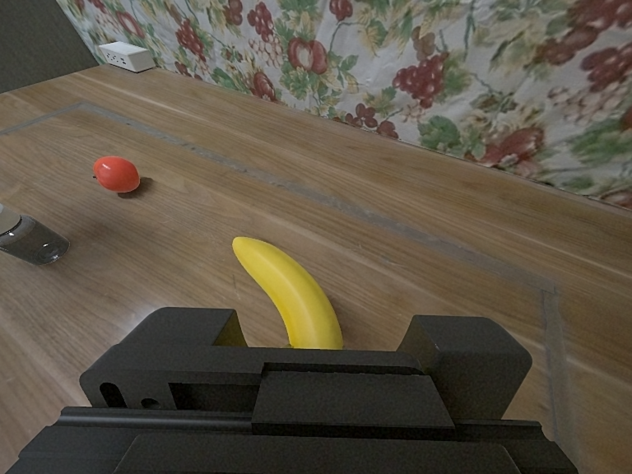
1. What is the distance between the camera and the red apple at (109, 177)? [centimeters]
32.6 centimeters
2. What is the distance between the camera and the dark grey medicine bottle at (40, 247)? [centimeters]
26.8 centimeters
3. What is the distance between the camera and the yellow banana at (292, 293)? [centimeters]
15.2 centimeters
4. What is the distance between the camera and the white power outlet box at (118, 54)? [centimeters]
63.8 centimeters
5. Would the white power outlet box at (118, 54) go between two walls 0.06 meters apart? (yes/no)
No
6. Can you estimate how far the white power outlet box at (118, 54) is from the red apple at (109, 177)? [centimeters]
61.8 centimeters
